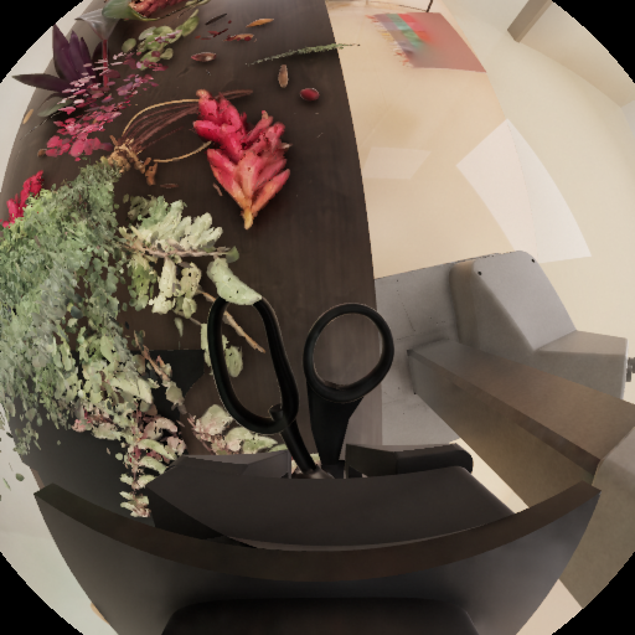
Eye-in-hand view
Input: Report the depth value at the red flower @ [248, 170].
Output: 13.5cm
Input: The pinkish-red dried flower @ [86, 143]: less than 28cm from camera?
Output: Yes
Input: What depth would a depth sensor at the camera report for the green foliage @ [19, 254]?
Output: 7.0cm
